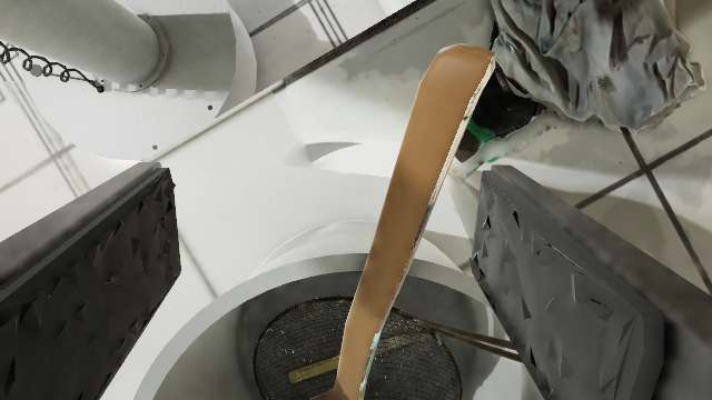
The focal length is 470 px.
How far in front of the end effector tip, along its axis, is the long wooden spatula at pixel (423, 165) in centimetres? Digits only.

12.1

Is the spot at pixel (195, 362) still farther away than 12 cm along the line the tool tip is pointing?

Yes

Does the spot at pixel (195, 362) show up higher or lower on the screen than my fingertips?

Lower

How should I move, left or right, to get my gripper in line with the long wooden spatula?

right

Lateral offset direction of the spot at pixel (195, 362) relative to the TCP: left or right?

left

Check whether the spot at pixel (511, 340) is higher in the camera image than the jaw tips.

No

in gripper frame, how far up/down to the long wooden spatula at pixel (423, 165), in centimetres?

2.1 down

